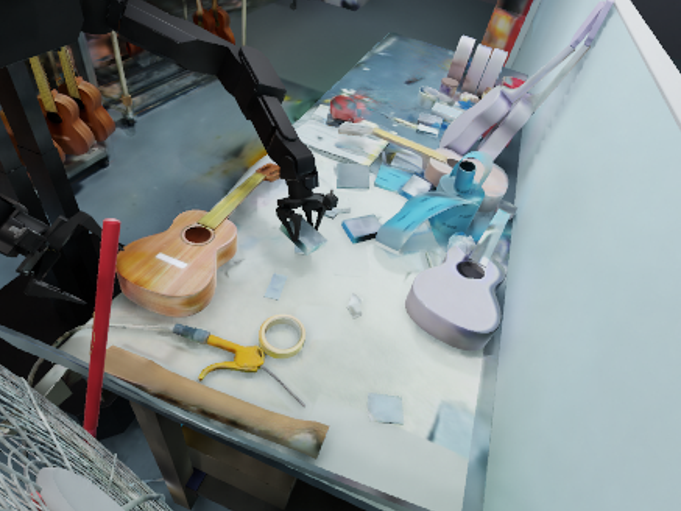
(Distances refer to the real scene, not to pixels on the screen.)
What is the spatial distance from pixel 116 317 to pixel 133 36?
621 mm

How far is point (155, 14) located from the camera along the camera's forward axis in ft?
3.07

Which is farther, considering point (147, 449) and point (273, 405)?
point (147, 449)

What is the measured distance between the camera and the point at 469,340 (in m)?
0.92

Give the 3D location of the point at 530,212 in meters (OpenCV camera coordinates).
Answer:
(0.538, -0.123, 1.150)

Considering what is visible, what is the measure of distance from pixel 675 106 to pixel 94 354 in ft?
3.04

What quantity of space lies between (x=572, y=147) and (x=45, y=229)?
1.09 metres

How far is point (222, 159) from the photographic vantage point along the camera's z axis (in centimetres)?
261.4

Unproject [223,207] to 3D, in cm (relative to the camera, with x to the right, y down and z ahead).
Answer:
(-29.0, -12.2, 105.4)

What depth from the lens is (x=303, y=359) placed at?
2.874 ft

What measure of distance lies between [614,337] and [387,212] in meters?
0.79

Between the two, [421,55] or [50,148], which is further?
[421,55]

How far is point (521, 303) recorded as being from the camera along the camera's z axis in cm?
94.1

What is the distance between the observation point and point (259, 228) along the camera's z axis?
1120mm

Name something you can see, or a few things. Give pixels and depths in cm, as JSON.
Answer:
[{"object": "blue sandpaper roll", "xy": [460, 211], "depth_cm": 116.3}]

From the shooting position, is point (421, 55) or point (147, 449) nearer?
point (147, 449)

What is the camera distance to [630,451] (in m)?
0.42

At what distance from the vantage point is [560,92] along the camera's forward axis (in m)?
1.34
